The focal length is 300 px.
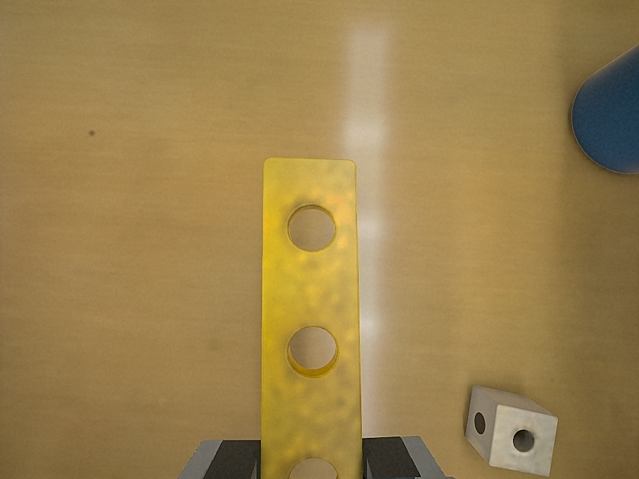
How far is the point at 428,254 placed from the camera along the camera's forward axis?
0.181 m

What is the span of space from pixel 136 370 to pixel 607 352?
27.4 centimetres

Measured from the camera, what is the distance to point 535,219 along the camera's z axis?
183 mm

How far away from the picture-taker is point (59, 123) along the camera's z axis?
18.3 cm

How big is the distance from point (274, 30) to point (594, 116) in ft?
0.627

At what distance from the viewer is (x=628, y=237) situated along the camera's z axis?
18.3cm

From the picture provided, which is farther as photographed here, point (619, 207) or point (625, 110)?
point (619, 207)

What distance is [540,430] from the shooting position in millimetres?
151

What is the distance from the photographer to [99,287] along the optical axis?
0.177 meters

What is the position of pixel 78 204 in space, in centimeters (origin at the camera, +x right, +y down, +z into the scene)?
(-14.2, -2.1, 18.0)

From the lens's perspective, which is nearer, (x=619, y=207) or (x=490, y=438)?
(x=490, y=438)

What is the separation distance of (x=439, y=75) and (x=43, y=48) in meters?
0.241

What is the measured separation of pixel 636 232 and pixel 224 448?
0.246m

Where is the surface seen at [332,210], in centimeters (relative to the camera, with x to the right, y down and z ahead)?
(0.3, -0.7, 7.6)

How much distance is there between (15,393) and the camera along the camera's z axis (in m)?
0.173

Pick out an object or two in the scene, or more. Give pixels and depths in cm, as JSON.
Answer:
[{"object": "yellow strip", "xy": [301, 397], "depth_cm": 7.2}, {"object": "white block", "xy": [503, 421], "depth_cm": 15.1}]

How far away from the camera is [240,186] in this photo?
18.2 cm
